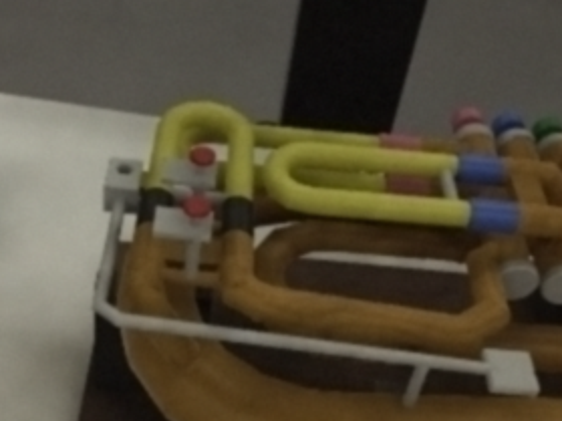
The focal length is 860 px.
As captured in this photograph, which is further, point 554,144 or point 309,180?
point 554,144

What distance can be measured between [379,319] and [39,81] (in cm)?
182.6

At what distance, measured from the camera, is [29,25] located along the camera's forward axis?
7.222 ft

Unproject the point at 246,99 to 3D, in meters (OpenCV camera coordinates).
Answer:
(-0.082, -0.269, 2.081)

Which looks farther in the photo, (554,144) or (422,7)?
(422,7)

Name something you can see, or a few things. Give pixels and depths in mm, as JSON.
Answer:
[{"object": "yellow u-shaped tube", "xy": [174, 119], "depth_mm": 399}]

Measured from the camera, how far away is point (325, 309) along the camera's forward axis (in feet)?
1.077

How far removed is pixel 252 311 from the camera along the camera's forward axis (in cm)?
32.1

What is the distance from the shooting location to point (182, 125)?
40.2 centimetres

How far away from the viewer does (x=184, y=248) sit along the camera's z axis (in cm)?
33.6

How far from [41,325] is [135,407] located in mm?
86

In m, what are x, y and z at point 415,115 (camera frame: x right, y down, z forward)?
(0.336, -0.236, 2.128)

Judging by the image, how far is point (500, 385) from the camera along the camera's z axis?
0.332m

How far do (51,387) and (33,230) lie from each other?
12.6 centimetres

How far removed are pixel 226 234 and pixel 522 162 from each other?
156 millimetres

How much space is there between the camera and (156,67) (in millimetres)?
2134

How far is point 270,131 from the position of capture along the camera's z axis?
449 mm

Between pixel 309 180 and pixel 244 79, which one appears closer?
pixel 309 180
